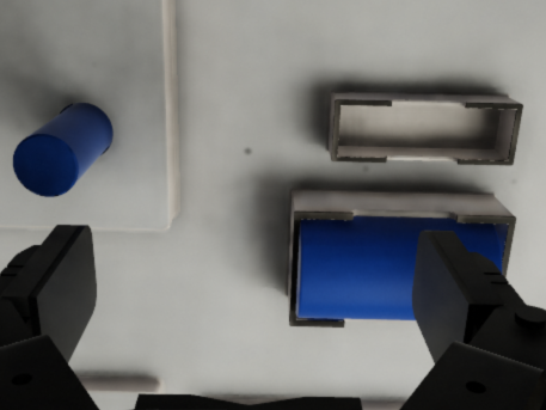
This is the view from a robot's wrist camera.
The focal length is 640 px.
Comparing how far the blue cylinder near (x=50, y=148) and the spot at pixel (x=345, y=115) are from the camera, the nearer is the blue cylinder near (x=50, y=148).
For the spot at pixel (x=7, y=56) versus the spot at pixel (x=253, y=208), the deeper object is the spot at pixel (x=253, y=208).
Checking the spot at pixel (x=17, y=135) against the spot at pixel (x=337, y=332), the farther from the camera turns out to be the spot at pixel (x=337, y=332).
